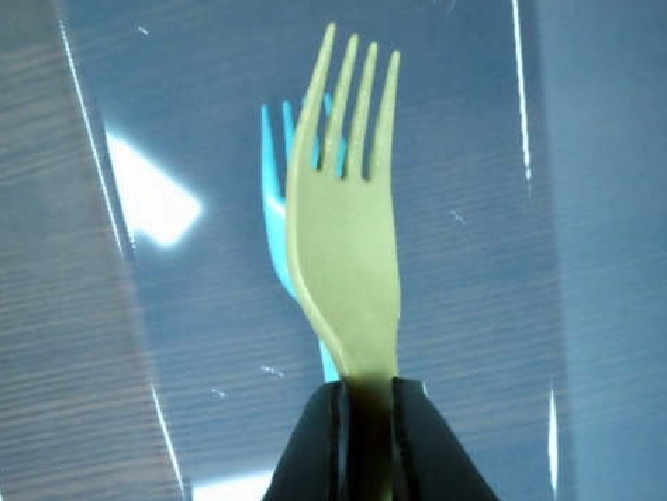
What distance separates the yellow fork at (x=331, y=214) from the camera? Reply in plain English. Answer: From the viewpoint of this photo, the yellow fork at (x=331, y=214) is 10.4 centimetres away.
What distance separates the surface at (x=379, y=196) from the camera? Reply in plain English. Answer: From the viewpoint of this photo, the surface at (x=379, y=196) is 11.2 centimetres away.
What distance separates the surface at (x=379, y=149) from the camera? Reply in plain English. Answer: From the viewpoint of this photo, the surface at (x=379, y=149) is 11.1 centimetres away.
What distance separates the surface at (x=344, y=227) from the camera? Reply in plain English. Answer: From the viewpoint of this photo, the surface at (x=344, y=227) is 10.6 centimetres away.
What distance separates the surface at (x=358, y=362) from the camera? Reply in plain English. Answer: From the viewpoint of this photo, the surface at (x=358, y=362) is 9.5 centimetres away.
